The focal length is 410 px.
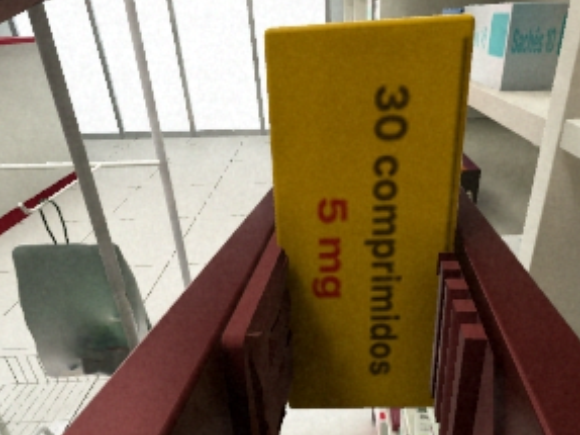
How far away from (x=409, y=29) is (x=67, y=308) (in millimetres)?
738

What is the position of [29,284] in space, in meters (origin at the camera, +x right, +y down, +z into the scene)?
(-0.377, 0.100, 0.680)

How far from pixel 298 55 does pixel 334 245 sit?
2.2cm

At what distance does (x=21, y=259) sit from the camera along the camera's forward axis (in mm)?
677

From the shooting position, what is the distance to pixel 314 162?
49 millimetres

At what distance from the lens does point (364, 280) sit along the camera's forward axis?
5.2cm

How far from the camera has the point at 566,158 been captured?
175 millimetres

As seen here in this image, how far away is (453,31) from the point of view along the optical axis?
0.135 ft

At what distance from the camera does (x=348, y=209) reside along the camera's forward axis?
1.95 inches

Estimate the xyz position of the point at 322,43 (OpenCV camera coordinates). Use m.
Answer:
(0.004, -0.018, 0.044)

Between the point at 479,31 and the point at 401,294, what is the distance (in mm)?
303

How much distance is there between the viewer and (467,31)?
1.60 inches

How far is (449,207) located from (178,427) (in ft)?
0.116

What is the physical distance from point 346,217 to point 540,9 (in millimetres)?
265

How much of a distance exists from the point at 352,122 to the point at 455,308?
23 millimetres

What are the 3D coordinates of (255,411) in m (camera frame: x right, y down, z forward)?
(-0.003, 0.019, 0.041)

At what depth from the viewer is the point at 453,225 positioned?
48 millimetres

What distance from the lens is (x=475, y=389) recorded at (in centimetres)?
3.7
